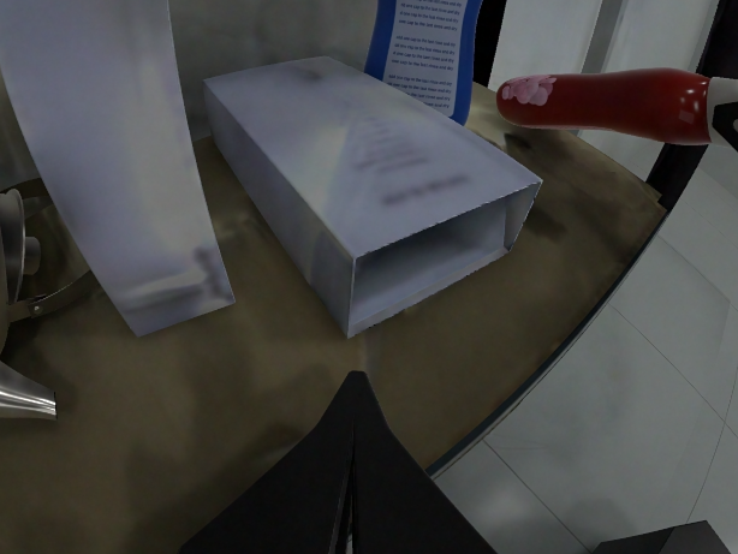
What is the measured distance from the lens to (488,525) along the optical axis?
555 mm

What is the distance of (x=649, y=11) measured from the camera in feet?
2.31

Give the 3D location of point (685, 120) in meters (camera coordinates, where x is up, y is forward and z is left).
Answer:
(0.095, 0.152, -0.192)

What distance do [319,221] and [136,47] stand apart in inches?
3.41

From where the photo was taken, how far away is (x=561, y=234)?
22.0 cm

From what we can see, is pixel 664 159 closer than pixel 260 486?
No

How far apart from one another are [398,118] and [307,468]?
0.18m

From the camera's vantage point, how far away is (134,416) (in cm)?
12.5

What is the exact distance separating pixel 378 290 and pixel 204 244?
7.4cm

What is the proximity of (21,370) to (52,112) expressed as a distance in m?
0.14

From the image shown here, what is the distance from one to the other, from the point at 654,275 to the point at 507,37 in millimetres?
1026

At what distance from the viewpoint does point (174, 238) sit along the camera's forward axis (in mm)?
126

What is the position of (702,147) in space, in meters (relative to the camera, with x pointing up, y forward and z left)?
(0.119, 0.227, -0.307)

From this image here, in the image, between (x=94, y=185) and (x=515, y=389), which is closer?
(x=94, y=185)

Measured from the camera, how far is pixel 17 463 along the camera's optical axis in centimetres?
9.7

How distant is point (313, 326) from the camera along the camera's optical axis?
16.3cm

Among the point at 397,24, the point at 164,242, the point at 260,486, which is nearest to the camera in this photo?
the point at 260,486

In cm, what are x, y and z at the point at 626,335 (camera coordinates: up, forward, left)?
(-16.6, 85.9, -72.7)

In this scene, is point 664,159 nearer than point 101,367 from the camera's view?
No

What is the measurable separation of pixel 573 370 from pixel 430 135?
32.25 inches

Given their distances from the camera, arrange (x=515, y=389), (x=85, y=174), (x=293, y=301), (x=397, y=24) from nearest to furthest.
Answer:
(x=85, y=174)
(x=515, y=389)
(x=293, y=301)
(x=397, y=24)

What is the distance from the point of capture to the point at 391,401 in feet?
0.47

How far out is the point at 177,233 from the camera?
0.409ft
